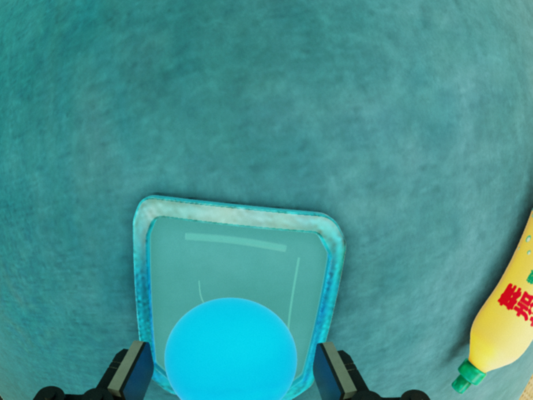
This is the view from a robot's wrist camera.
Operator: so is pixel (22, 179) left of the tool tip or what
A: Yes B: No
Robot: A
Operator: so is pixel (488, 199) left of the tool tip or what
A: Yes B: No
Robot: B
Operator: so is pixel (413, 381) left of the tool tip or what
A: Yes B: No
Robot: B
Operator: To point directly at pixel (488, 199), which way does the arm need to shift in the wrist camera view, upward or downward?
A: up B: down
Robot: A
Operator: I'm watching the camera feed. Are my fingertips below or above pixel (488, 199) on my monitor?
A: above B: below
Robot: B
